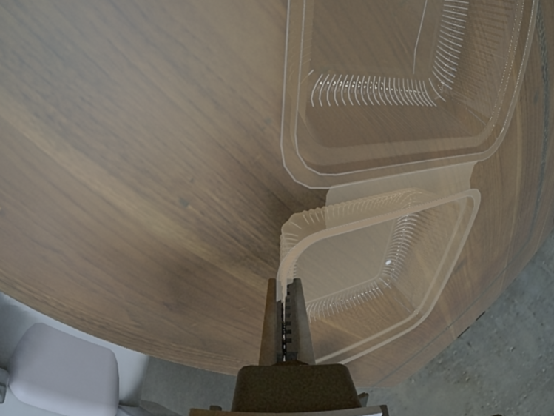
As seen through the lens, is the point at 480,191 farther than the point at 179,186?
Yes

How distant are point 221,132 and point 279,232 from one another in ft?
0.23

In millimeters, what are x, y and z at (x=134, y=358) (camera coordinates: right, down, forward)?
(-241, 256, 401)

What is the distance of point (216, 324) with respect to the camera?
19.9cm

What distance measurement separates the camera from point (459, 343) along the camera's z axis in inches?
24.86

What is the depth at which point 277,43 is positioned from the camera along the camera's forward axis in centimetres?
11.1

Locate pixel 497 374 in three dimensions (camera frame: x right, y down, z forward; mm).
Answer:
(587, 444, 514)

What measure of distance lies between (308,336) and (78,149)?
12.3 cm

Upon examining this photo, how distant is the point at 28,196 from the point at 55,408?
37.9cm

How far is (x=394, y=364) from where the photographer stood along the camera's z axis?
1.563 ft

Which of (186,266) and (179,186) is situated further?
(186,266)

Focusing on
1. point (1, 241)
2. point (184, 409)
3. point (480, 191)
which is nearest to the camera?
point (1, 241)

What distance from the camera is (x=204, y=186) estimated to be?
0.449 feet

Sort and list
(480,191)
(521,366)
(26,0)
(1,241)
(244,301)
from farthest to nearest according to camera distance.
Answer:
1. (521,366)
2. (480,191)
3. (244,301)
4. (1,241)
5. (26,0)

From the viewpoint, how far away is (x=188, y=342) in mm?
201

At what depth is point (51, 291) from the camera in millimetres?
132

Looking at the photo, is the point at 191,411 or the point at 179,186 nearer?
the point at 191,411

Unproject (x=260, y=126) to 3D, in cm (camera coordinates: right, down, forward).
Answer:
(-0.8, -3.8, 13.1)

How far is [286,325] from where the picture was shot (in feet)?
0.35

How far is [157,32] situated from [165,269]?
0.12 metres

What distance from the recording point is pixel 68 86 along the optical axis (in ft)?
0.29

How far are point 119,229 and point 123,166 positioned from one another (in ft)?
0.11
